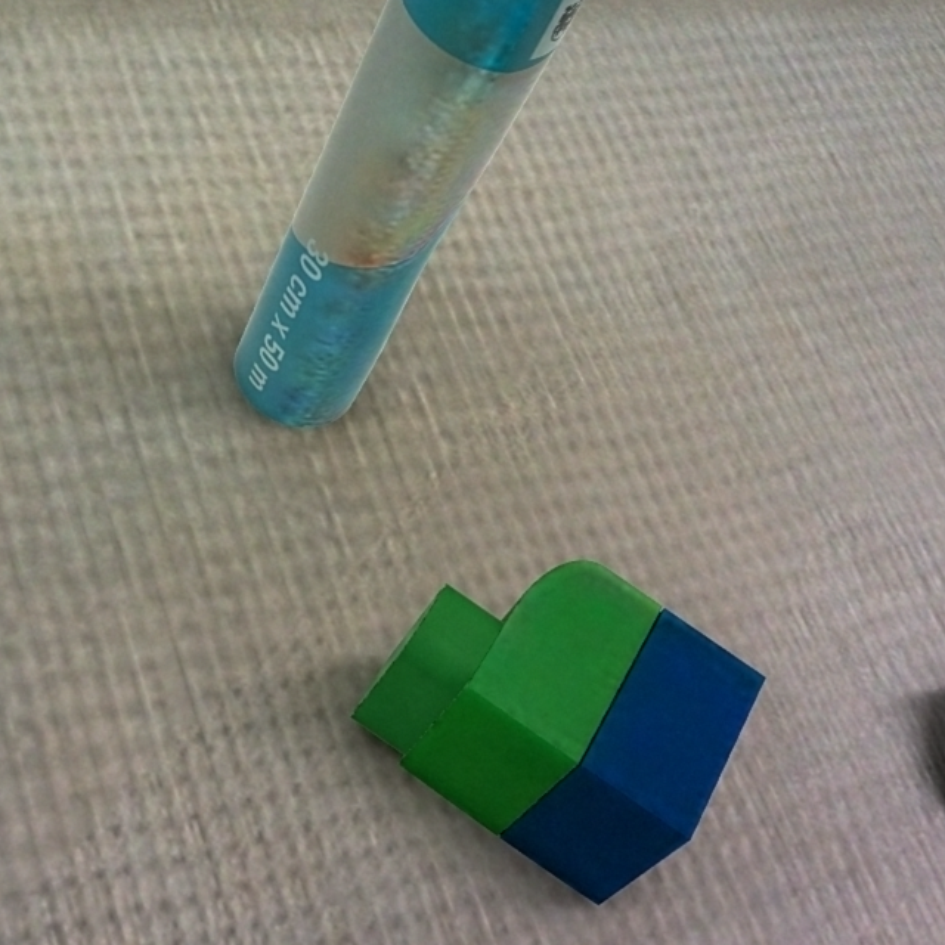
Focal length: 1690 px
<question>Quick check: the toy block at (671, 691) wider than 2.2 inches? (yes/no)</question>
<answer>No</answer>
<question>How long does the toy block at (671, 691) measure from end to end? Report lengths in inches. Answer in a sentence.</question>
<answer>Judging from the image, the toy block at (671, 691) is about 3.4 inches long.</answer>
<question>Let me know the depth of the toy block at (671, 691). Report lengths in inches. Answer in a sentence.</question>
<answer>The toy block at (671, 691) has a depth from the camera of 19.6 inches.</answer>
